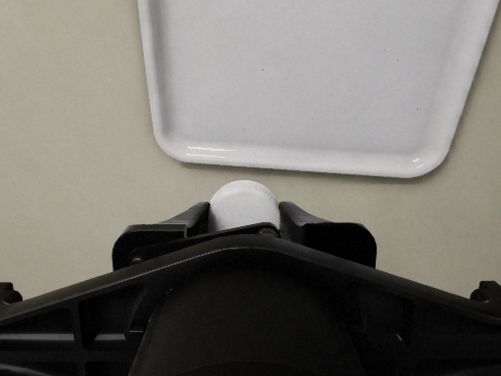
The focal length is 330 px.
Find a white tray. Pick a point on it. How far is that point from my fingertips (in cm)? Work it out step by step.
Where the fingertips would meet: at (244, 220), depth ≈ 18.1 cm
White tray: at (389, 57), depth ≈ 26.1 cm
Forward = object depth - fingertip depth = 26.1 - 18.1 = 8.0 cm
Right of the fingertips ≈ 11.6 cm
Down from the fingertips ≈ -11.1 cm
Total distance = sqrt(forward^2 + right^2 + down^2) = sqrt(8.0^2 + 11.6^2 + (-11.1)^2) = 17.9 cm
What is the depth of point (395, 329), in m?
0.095
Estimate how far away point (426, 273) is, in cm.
36.0
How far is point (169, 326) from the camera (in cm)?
7.1
